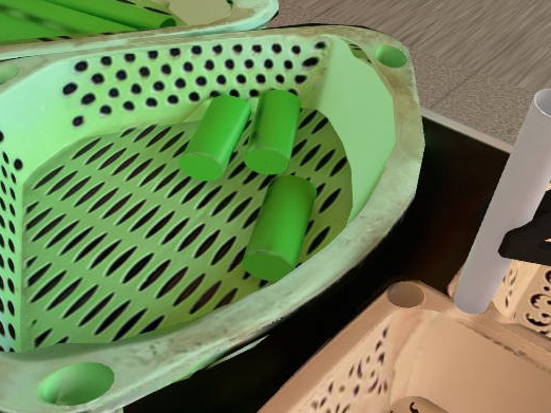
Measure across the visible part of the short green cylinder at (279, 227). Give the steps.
True size ~ 3.1 cm
Opposite edges: (256, 220), (304, 236)
Size in pixels = sqrt((304 - 256)**2 + (236 - 220)**2) = 51 px
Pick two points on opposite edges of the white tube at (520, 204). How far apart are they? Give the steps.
True size ~ 1.8 cm
Opposite edges: (495, 192), (535, 211)
Size in pixels = sqrt((535 - 495)**2 + (211 - 192)**2) = 44 px
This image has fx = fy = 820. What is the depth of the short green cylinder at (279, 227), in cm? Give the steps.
Distance = focal length * true size / size in pixels = 820 * 3.1 / 51 = 49.8 cm
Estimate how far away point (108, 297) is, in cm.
47.1
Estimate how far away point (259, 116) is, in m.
0.588
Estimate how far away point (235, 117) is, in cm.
58.4
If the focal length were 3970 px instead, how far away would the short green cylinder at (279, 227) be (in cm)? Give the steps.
Distance = focal length * true size / size in pixels = 3970 * 3.1 / 51 = 241.3 cm
